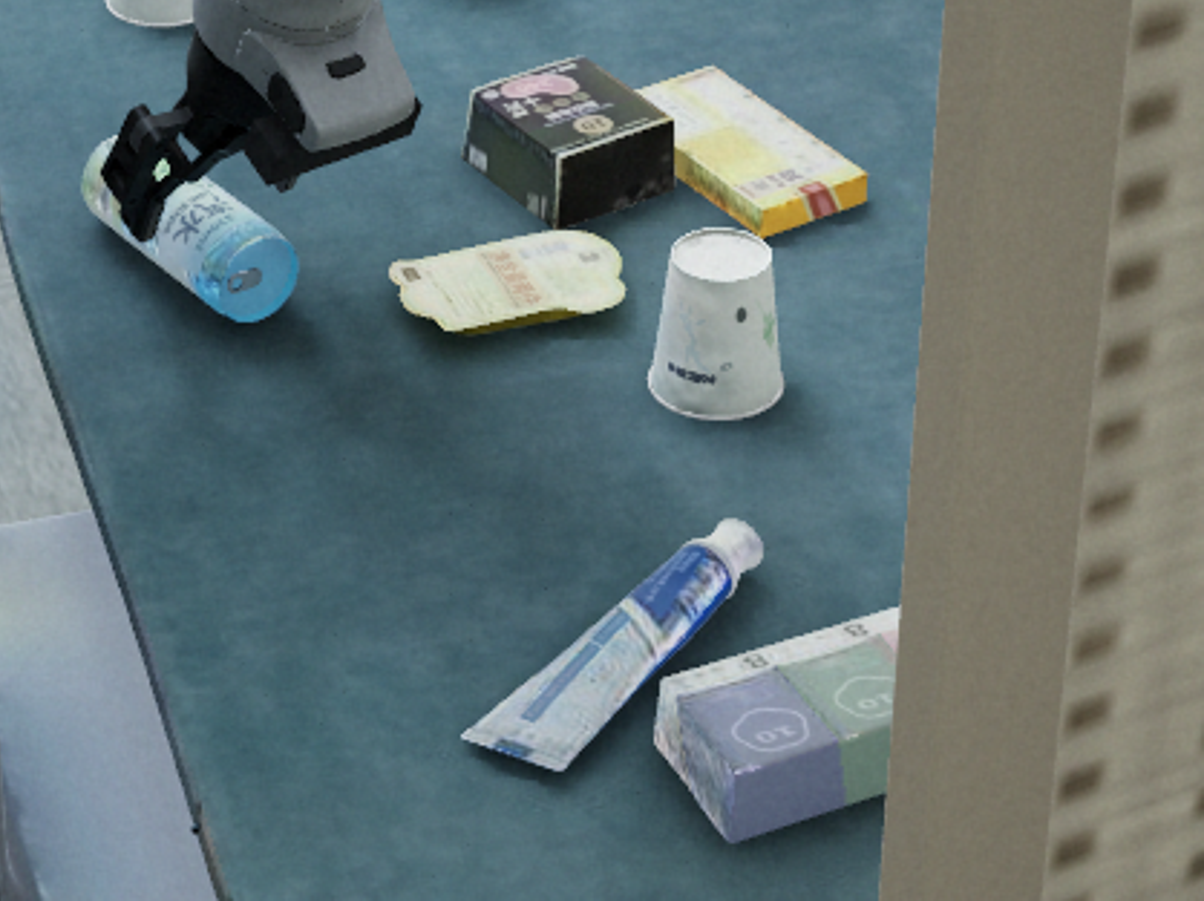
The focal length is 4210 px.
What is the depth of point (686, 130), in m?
2.420
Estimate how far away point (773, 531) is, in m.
2.124
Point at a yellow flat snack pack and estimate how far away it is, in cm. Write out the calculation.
Location: (528, 280)
Endpoints: (406, 305), (621, 261)
Apparent size = √((621 − 406)² + (305 − 261)²) = 219 px
Physical size ≈ 12.5 cm
Distance from the camera = focal length × physical size / apparent size = 4210 × 12.5 / 219 = 240.3 cm
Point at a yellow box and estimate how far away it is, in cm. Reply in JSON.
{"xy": [733, 154], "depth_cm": 239.7}
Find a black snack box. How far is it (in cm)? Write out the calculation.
Location: (574, 139)
Endpoints: (478, 172), (661, 111)
Apparent size = √((661 − 478)² + (172 − 111)²) = 193 px
Physical size ≈ 11.2 cm
Distance from the camera = focal length × physical size / apparent size = 4210 × 11.2 / 193 = 244.3 cm
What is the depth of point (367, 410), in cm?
222.3
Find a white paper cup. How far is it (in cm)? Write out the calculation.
Location: (715, 369)
Endpoints: (715, 227), (715, 420)
Apparent size = 420 − 227 = 193 px
Physical size ≈ 10.2 cm
Distance from the camera = focal length × physical size / apparent size = 4210 × 10.2 / 193 = 222.5 cm
